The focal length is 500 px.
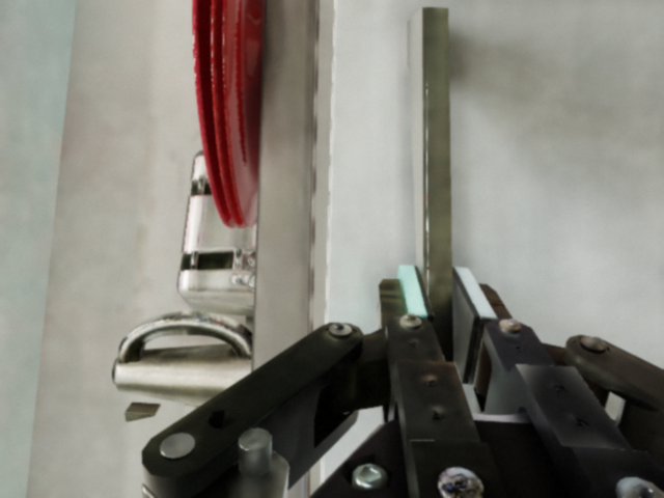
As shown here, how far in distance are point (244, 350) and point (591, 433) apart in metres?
0.657

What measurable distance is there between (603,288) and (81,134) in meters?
1.096

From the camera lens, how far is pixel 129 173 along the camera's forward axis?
1.036 metres

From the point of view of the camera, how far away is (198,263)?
76.9 centimetres

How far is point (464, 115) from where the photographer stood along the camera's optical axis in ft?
0.639

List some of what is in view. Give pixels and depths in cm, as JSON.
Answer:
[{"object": "steel kettle", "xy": [149, 368], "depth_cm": 73.3}]

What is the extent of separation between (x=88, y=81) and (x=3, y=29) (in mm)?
233

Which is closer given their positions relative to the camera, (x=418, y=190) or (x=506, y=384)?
(x=506, y=384)

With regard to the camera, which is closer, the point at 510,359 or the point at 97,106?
the point at 510,359

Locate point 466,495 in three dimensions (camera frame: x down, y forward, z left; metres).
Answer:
(0.033, 0.067, -0.018)

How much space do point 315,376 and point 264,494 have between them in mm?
27

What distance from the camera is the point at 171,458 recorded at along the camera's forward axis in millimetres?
82

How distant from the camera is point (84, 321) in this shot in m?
0.988

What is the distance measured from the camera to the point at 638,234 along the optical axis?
0.623 ft

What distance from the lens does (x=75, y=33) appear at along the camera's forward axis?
1079mm

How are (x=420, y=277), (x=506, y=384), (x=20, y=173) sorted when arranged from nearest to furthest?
(x=506, y=384)
(x=420, y=277)
(x=20, y=173)

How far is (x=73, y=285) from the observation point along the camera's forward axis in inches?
39.28

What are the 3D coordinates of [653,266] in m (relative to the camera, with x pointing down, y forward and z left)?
(0.006, 0.188, -0.122)
